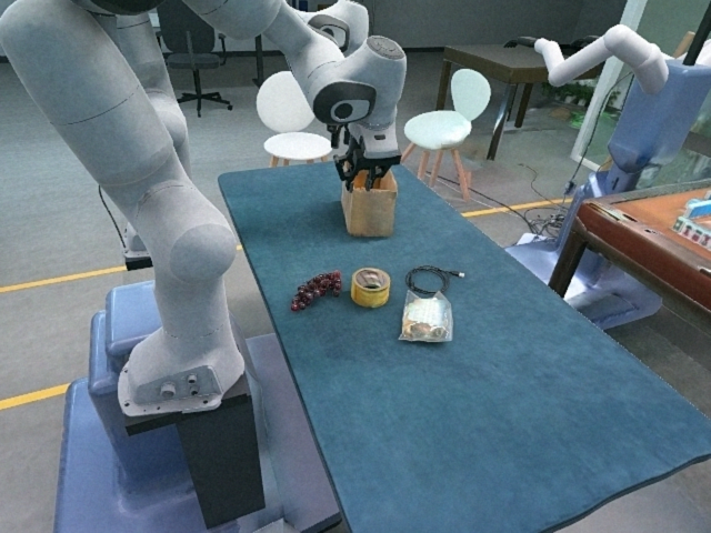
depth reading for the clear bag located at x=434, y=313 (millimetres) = 986
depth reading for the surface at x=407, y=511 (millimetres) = 681
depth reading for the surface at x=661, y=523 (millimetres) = 1427
